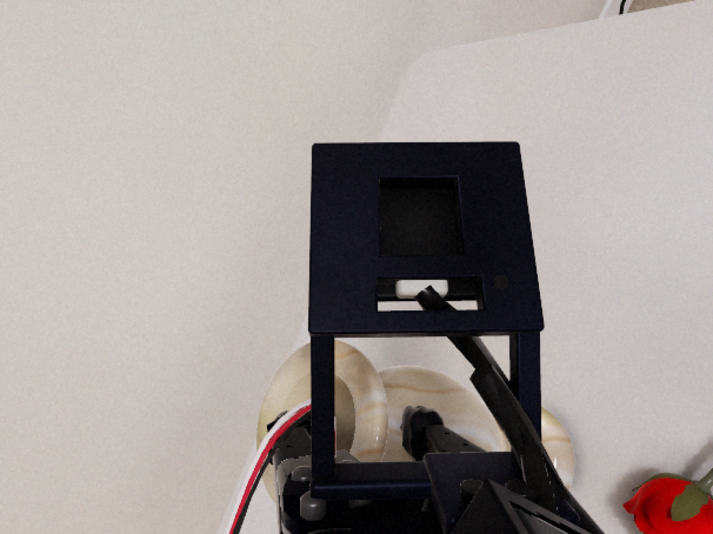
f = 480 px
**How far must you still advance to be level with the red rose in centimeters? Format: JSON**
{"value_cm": 4.5}

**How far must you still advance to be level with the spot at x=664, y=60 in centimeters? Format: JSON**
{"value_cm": 19.1}

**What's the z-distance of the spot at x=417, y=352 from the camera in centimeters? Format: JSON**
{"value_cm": 41.6}

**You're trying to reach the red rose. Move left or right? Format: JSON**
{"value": "right"}

